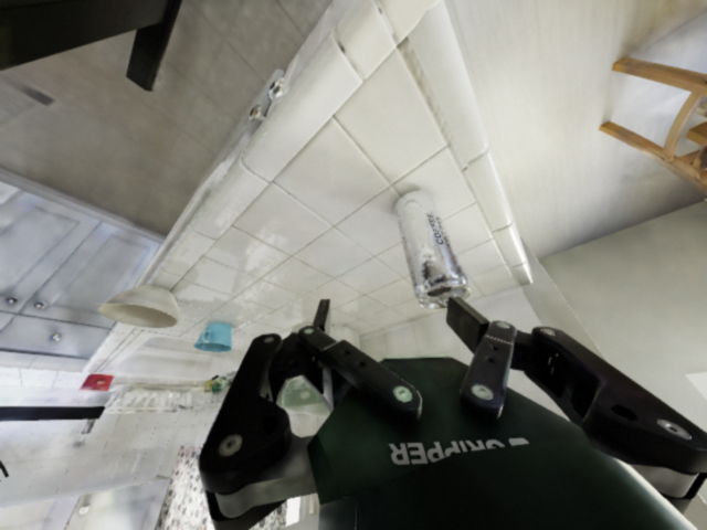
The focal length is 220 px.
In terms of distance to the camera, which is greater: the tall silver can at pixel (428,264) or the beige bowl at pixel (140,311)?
I'd go with the beige bowl.

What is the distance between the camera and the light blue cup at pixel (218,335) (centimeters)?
Roughly 61.4 cm from the viewpoint.

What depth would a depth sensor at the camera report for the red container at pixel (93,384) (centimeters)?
105.9 cm from the camera.

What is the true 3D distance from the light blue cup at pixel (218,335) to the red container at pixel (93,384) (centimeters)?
approx 106.8 cm

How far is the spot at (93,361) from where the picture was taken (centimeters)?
Roughly 89.1 cm.

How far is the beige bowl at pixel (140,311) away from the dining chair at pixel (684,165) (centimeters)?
roughly 191.2 cm

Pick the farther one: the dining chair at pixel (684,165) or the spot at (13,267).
The spot at (13,267), by depth.

